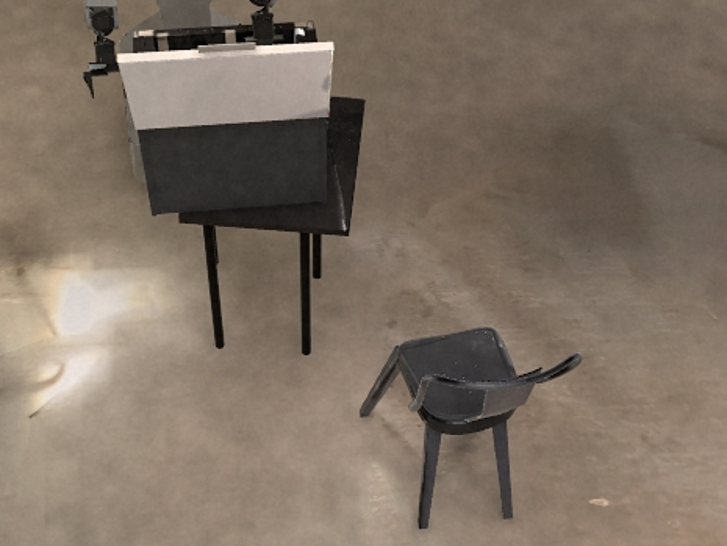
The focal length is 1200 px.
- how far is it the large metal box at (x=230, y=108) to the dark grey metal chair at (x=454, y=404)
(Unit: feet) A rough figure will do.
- 3 ft
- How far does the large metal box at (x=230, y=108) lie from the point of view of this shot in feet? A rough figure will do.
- 10 ft
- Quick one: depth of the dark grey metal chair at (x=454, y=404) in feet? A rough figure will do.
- 11 ft
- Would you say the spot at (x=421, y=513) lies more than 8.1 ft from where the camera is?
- yep
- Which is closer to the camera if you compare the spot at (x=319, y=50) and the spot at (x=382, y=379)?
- the spot at (x=319, y=50)
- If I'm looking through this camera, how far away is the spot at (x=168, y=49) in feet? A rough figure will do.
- 11 ft
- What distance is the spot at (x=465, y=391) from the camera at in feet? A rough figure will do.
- 11 ft
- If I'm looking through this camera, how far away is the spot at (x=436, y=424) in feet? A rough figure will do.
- 11 ft
